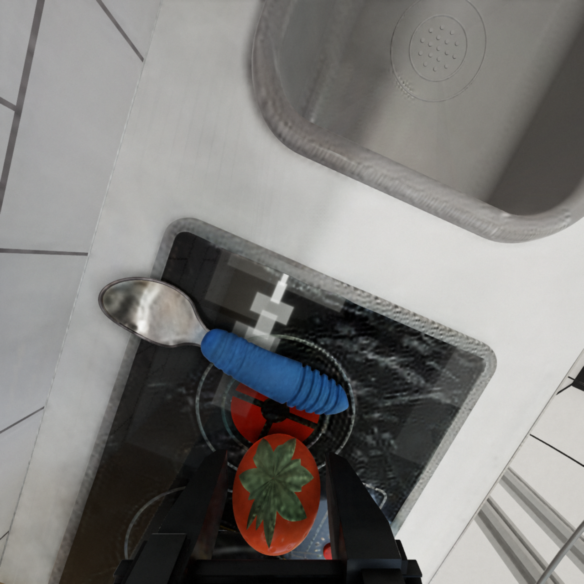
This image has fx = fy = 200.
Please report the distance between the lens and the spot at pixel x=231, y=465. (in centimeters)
12.1 cm
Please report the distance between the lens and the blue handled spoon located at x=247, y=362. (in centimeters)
9.6 cm
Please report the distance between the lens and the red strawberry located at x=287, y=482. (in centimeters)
8.8 cm
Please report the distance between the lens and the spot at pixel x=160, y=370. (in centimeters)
11.3 cm
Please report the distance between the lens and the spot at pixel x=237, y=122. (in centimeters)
9.9 cm
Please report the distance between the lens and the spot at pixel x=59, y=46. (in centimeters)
7.0 cm
